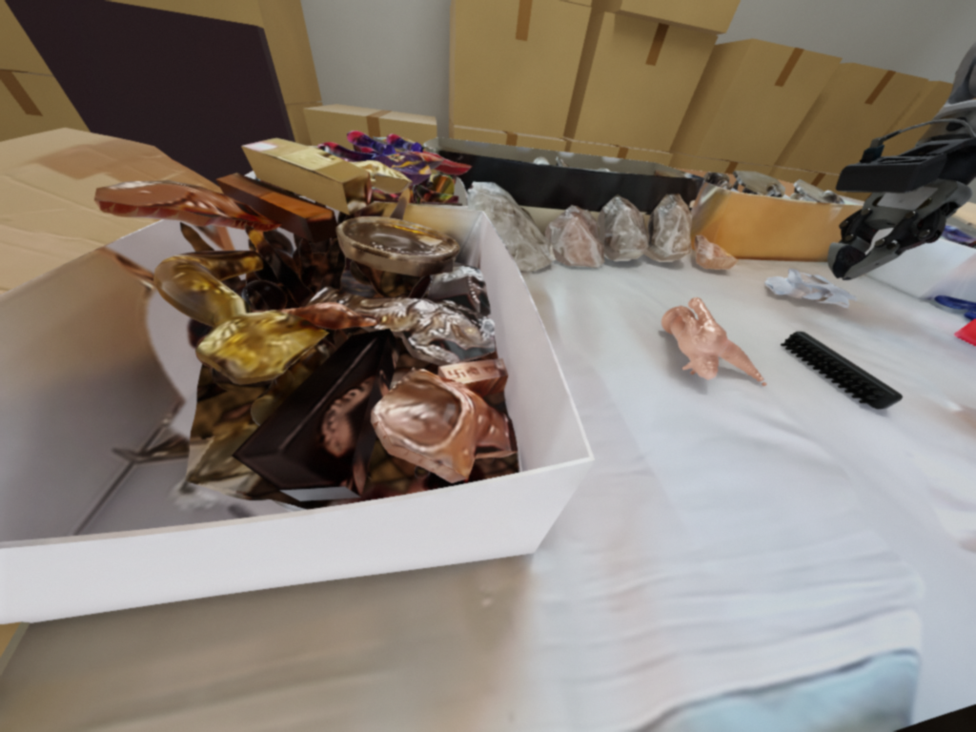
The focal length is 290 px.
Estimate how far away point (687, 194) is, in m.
0.54
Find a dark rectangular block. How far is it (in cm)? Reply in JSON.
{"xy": [335, 422], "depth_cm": 14.4}
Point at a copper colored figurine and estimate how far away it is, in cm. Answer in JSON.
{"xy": [701, 353], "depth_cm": 26.4}
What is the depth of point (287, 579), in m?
0.12
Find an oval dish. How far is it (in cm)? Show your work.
Location: (395, 237)
Endpoints: (337, 235), (455, 257)
Size in the image = √((455 − 337)² + (257 − 235)²) = 120 px
Real size ≈ 8.9 cm
Depth = focal length × real size ÷ size in the image = 290 × 8.9 ÷ 120 = 21.5 cm
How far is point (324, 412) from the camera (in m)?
0.15
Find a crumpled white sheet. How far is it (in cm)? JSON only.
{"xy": [831, 292], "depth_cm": 44.2}
